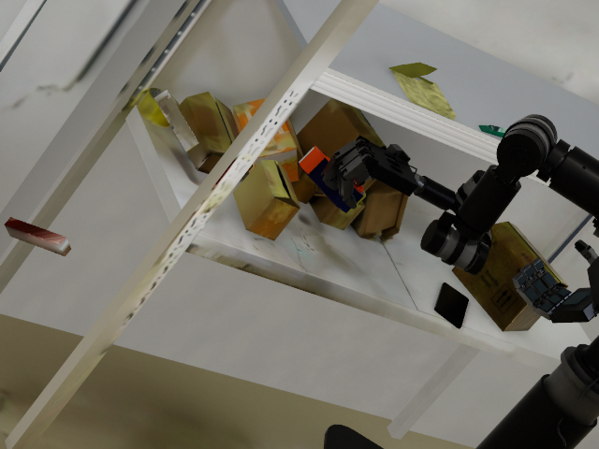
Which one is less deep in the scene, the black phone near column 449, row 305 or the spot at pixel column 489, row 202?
The spot at pixel column 489, row 202
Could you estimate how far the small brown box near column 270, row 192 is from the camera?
402 centimetres
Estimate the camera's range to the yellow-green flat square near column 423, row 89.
396 centimetres
